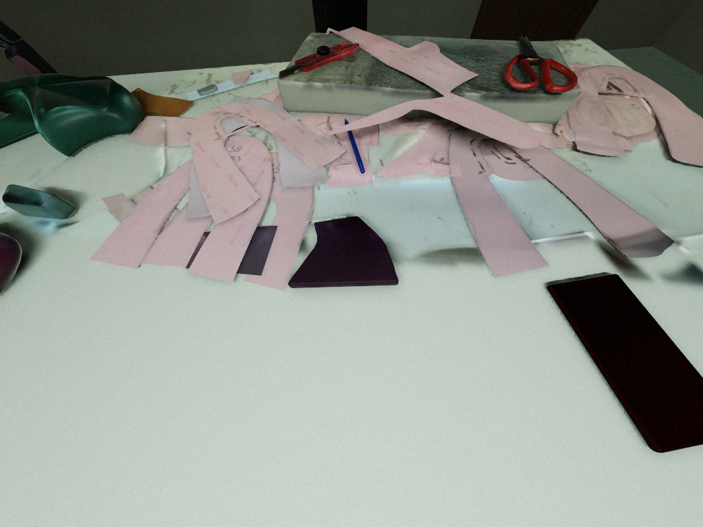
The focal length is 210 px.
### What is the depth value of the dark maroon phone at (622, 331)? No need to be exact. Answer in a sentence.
The camera is separated from the dark maroon phone at (622, 331) by 21 centimetres.

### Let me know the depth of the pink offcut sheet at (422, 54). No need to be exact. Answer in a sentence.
Along the camera's viewing axis, the pink offcut sheet at (422, 54) is 39 centimetres out.

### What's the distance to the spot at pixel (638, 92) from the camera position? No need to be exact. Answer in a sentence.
From the lens, the spot at pixel (638, 92) is about 39 centimetres away.

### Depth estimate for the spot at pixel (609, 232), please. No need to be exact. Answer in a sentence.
The spot at pixel (609, 232) has a depth from the camera of 26 centimetres.

